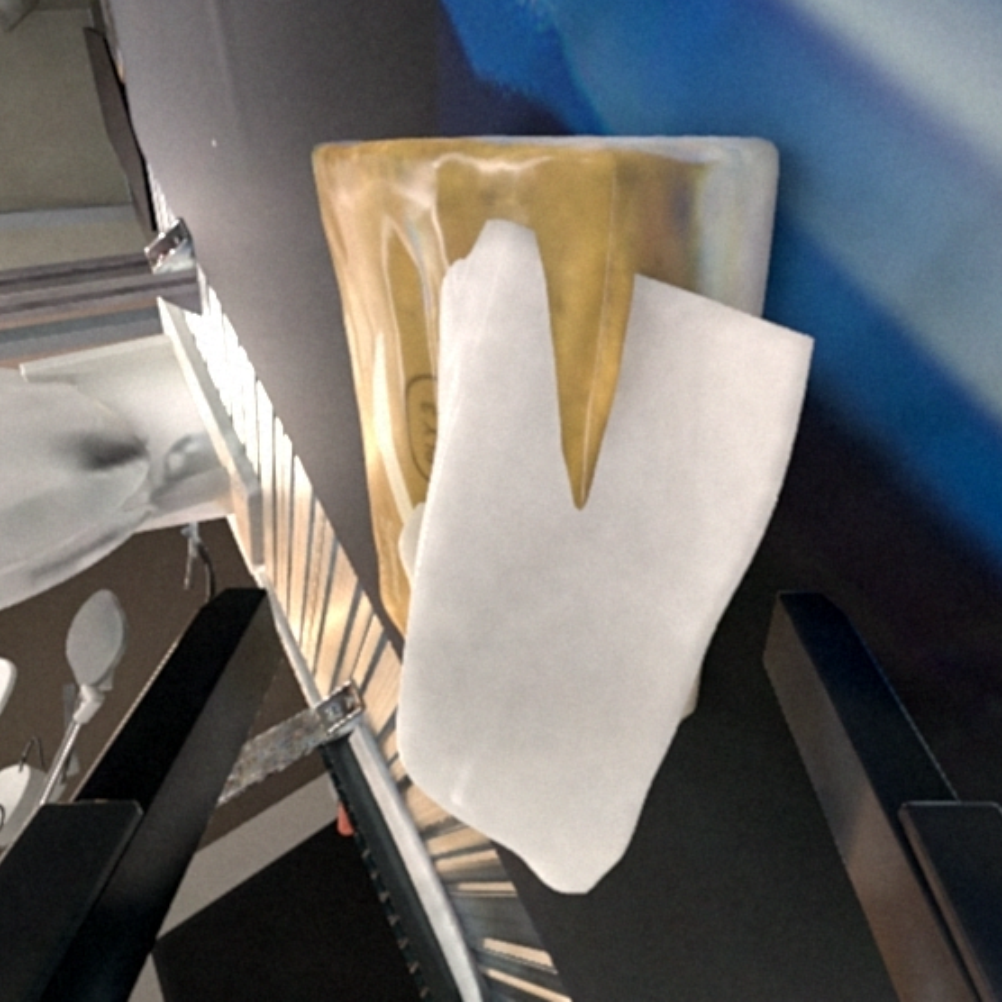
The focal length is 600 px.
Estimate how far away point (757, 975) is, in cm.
17.5
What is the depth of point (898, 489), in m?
0.103
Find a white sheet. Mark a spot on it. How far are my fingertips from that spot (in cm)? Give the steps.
Where the fingertips would meet: pixel (520, 624), depth ≈ 10.3 cm
White sheet: pixel (579, 601), depth ≈ 10.3 cm
Ahead = object depth − fingertip depth = 10.3 − 10.3 = 0.0 cm
Right of the fingertips ≈ 1.0 cm
Down from the fingertips ≈ -0.4 cm
Distance = √(ahead² + right² + down²) = √(0.0² + 1.0² + (-0.4)²) = 1.1 cm
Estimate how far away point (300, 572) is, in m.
0.579
